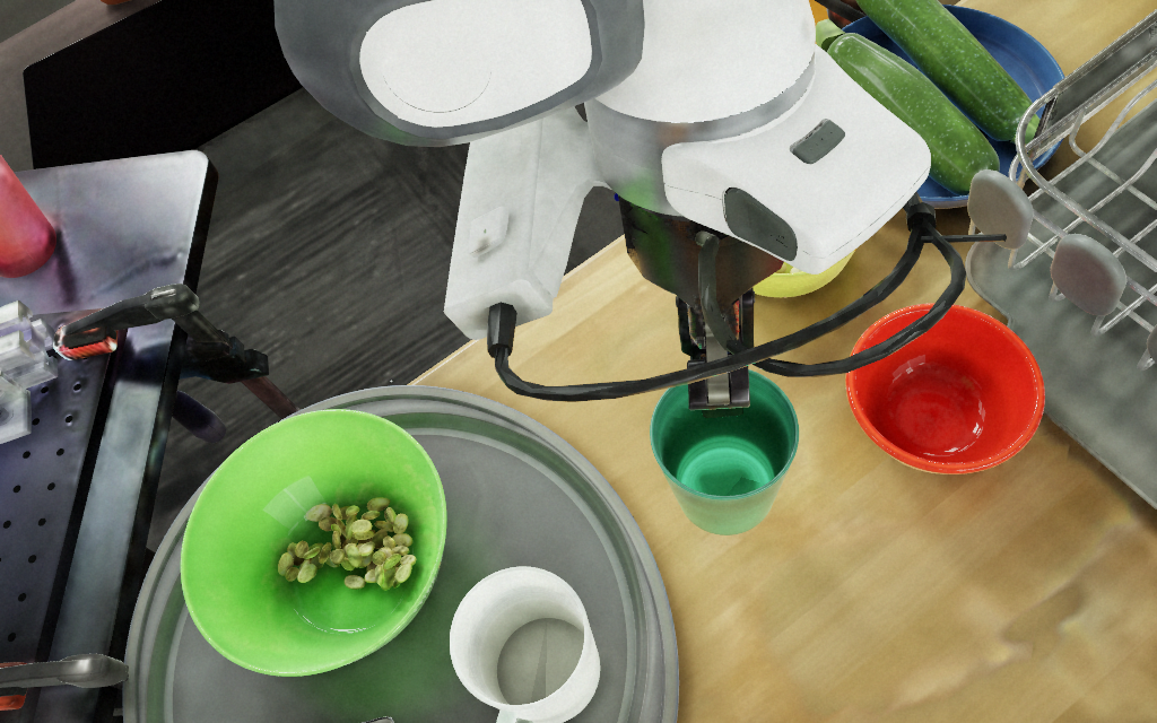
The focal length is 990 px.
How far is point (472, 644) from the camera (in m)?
0.541
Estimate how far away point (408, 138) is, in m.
0.320
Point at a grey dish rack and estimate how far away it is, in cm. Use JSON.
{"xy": [1129, 53], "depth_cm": 61.4}
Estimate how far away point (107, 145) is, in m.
1.927
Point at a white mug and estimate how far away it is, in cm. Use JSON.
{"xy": [531, 643], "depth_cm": 58.6}
